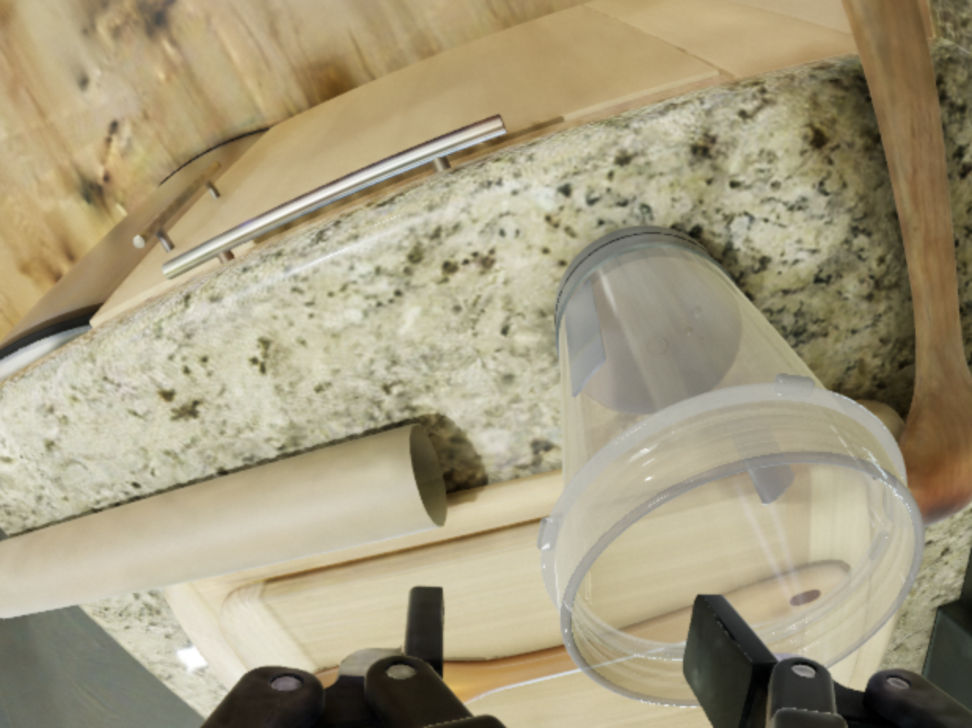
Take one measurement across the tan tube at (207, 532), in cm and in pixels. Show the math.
Real size ≈ 4.6 cm
Edges: (196, 483), (217, 575)
Apparent size = √((217 − 196)² + (575 − 483)²) = 94 px
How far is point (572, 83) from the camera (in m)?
0.44
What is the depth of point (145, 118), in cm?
101.0
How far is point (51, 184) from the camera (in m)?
1.08
